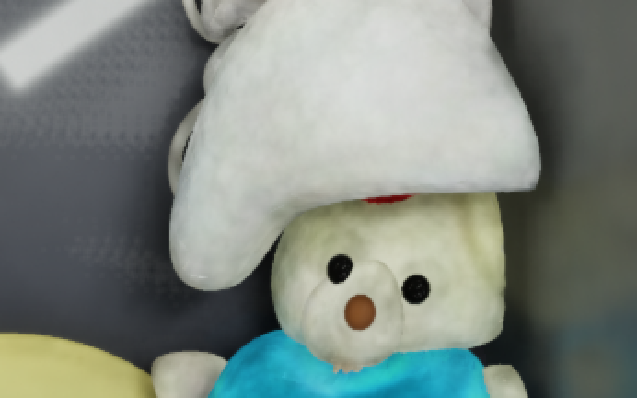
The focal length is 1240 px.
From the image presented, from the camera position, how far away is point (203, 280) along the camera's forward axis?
6.22 inches

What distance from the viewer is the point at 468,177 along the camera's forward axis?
0.514ft

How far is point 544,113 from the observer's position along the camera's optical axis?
0.16m

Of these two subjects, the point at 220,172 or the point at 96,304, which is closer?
the point at 220,172

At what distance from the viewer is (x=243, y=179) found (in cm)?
15.3

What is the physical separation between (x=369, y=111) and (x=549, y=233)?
31 mm

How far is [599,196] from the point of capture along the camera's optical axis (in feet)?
0.49

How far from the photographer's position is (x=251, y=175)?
0.15 metres

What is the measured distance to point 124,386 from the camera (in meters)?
0.18

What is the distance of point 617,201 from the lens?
14.5 cm

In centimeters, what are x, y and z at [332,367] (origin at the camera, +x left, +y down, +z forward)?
(-0.2, 2.2, 16.8)

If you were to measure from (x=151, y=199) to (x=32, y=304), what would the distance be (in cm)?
2.3

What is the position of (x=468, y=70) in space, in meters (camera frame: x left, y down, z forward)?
(-0.019, -0.016, 0.156)

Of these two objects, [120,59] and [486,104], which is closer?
[486,104]

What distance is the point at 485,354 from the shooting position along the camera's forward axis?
0.642 feet

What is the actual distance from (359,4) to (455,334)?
4.7cm

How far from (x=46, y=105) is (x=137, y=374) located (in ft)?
0.13

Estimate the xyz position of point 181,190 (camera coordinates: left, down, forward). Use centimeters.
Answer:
(1.7, -0.1, 15.7)

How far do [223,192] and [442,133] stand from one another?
0.03m
